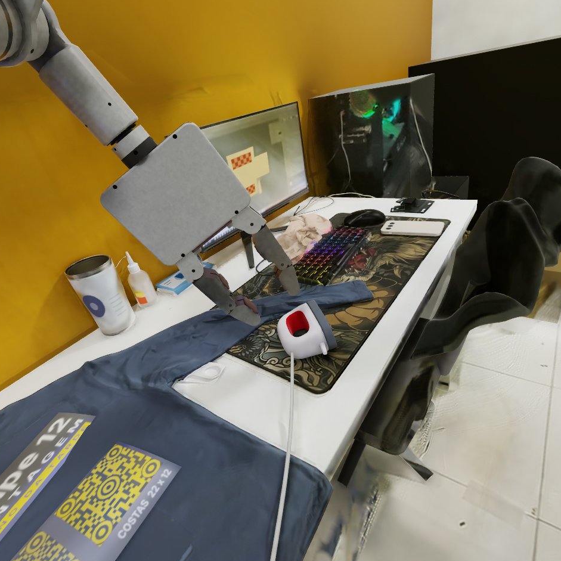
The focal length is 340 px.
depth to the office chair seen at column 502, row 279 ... 0.721 m.
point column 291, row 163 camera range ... 1.088 m.
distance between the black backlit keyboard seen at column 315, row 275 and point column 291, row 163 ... 0.477 m.
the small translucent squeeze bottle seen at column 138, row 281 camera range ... 0.818 m.
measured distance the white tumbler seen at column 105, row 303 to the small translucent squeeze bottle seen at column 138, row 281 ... 0.107 m.
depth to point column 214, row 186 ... 0.451 m.
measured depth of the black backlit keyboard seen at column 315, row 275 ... 0.775 m.
